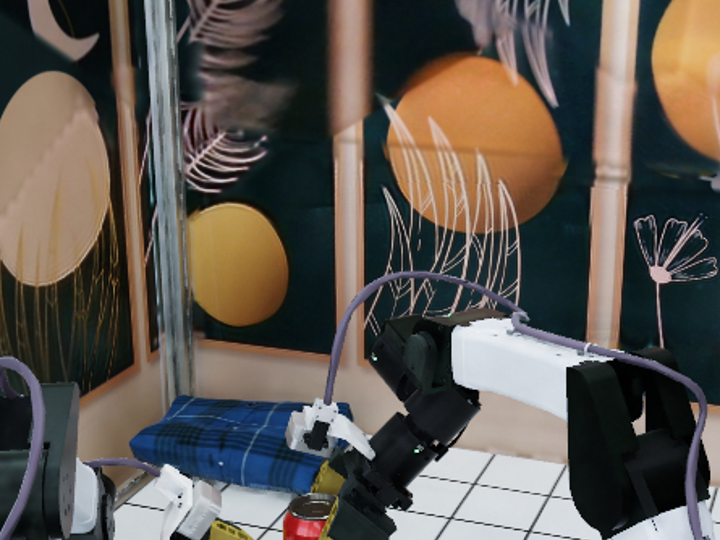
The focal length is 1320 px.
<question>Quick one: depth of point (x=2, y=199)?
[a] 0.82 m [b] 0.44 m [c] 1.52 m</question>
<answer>c</answer>
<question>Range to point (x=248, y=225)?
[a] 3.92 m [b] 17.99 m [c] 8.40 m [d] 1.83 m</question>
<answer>d</answer>
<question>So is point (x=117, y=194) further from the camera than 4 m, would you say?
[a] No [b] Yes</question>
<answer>a</answer>
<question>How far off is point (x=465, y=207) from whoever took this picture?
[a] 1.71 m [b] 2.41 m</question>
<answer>a</answer>
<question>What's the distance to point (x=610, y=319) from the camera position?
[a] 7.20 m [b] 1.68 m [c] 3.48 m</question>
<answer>b</answer>
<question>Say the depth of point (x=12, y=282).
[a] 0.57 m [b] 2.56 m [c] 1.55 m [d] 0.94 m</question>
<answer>c</answer>
